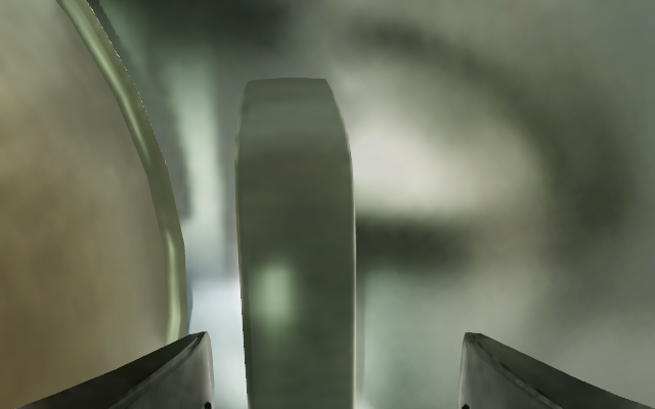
Tell me the distance from the camera to point <43, 134>.
roughly 0.087 m

Range to point <62, 301>?
roughly 0.089 m

When you look at this photo, can you tell me which of the two, point <11, 244> or point <437, 5>, is positioned farther away from the camera that took it?
point <437, 5>

the depth at point <218, 217>?
roughly 0.120 m

Tell me the distance from the viewpoint to point <482, 91>.
roughly 0.117 m

